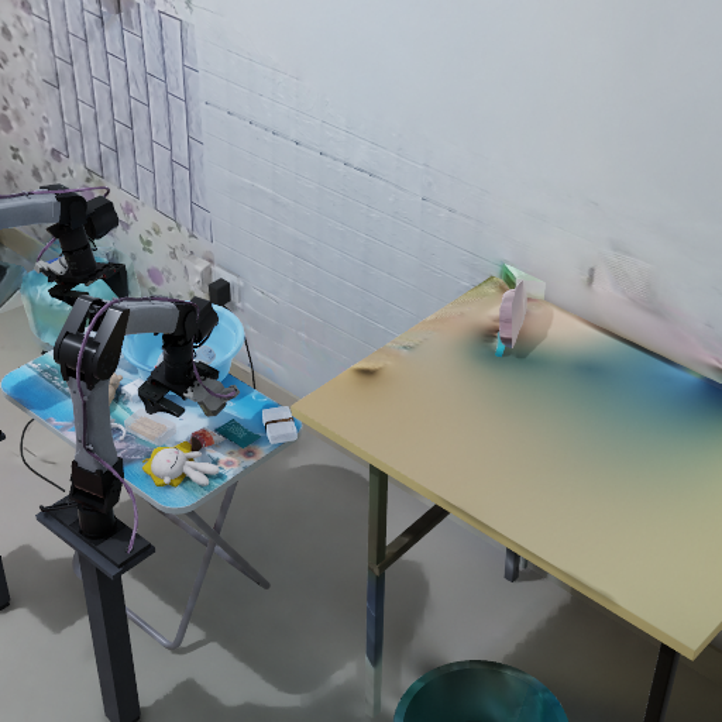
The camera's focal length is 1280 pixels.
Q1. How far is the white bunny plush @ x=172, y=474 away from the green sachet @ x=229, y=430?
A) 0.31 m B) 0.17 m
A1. B)

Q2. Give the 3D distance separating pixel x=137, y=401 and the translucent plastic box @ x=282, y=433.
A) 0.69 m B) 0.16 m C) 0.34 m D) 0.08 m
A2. C)

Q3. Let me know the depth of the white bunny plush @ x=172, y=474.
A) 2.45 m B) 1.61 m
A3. A)

